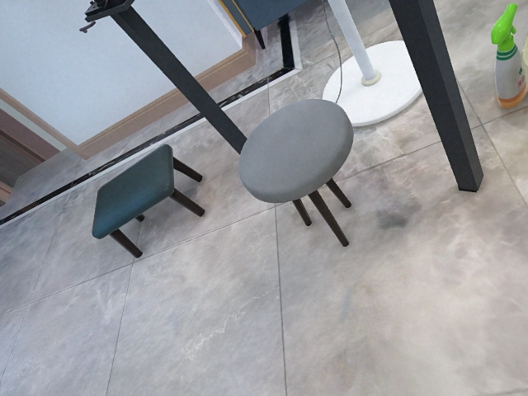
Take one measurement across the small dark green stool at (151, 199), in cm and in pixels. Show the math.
Real size: about 41.5 cm
Opposite edges: (95, 238), (196, 170)
Size in pixels = sqrt((196 - 95)^2 + (238 - 170)^2) = 122 px
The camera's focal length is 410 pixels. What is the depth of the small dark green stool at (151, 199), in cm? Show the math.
Depth = focal length * real size / size in pixels = 410 * 41.5 / 122 = 139.5 cm
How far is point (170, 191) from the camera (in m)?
1.296
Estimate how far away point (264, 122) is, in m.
1.009
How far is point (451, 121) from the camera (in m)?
0.769
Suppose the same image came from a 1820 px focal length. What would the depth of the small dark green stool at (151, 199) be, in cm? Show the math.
Depth = focal length * real size / size in pixels = 1820 * 41.5 / 122 = 619.1 cm
